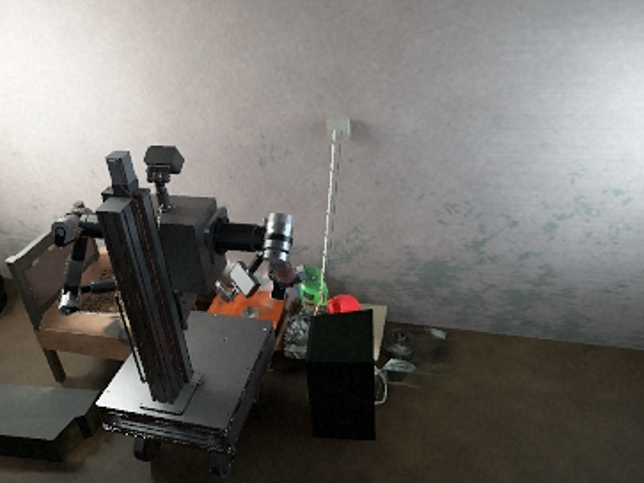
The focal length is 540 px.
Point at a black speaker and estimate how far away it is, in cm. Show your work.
Position in the image: (350, 350)
Endpoints: (339, 312), (341, 438)
Span in the image = sqrt((341 - 339)^2 + (438 - 312)^2) = 126 px
True span ≈ 49.2 cm
Depth = focal length * true span / span in the image = 540 * 49.2 / 126 = 210.9 cm
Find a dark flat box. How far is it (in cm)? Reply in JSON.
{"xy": [52, 435], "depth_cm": 212.6}
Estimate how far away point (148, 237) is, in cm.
162.4
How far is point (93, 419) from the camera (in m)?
2.266
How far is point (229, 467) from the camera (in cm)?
204.4
